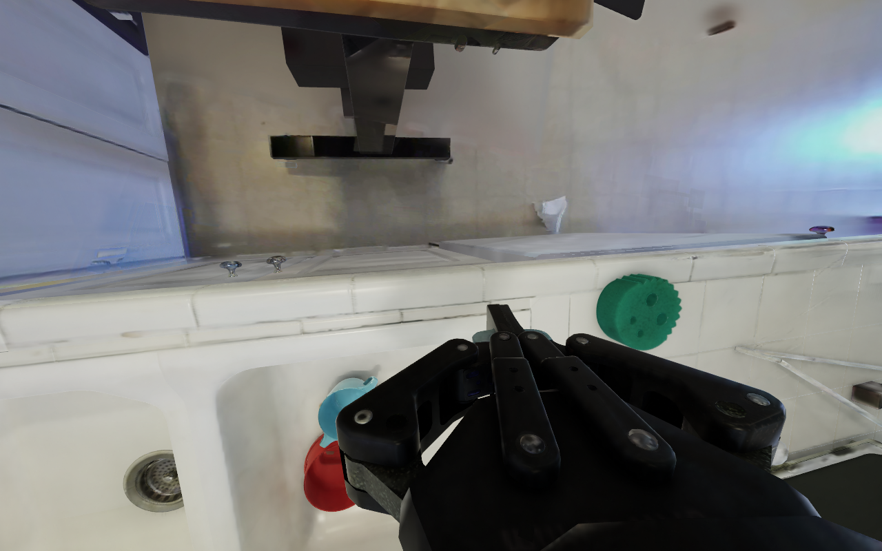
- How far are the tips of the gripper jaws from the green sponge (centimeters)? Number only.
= 29.4
